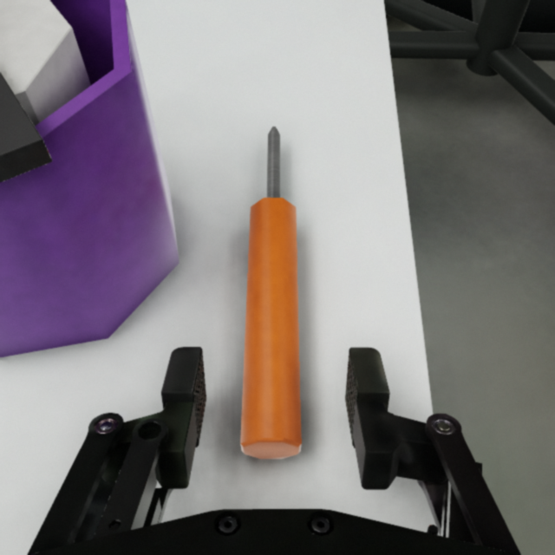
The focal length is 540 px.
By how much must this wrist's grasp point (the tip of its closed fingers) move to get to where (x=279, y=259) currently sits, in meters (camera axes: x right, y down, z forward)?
(0.001, -0.034, 0.025)

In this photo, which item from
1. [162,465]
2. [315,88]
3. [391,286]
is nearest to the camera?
[162,465]

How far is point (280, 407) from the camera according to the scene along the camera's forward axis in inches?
5.58

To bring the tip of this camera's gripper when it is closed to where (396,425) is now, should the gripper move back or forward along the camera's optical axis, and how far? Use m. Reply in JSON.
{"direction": "back", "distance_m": 0.022}

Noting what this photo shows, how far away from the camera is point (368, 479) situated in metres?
0.120

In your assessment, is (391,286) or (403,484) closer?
(403,484)

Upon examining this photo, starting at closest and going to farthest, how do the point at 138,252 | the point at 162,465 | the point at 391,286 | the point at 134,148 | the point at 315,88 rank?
the point at 162,465, the point at 134,148, the point at 138,252, the point at 391,286, the point at 315,88

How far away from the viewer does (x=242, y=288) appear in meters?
0.183

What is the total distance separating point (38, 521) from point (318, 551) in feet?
0.291

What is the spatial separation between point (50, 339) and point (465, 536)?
0.126 m

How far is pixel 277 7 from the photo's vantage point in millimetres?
285

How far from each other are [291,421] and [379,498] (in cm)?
3.2

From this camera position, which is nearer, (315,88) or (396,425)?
(396,425)

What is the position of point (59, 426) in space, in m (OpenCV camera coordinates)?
(-0.063, 0.043, 0.155)

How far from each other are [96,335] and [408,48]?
709 mm

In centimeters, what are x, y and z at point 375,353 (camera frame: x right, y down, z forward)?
(2.6, 2.0, 14.1)

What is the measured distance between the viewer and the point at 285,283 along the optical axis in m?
0.165

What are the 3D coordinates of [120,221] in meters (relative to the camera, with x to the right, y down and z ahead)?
(-0.043, -0.015, 0.148)

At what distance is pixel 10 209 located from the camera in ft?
0.392

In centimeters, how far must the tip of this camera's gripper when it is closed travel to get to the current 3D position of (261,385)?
0.4

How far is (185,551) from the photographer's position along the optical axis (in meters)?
0.089

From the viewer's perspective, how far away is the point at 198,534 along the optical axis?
9.2 centimetres

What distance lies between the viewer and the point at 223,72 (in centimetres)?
25.2

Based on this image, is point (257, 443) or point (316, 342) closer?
point (257, 443)

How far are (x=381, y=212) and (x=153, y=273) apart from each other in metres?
0.087

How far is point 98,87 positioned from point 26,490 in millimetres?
107

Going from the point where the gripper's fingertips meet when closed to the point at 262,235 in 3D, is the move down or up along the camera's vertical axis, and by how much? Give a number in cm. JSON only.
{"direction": "up", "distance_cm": 4.2}
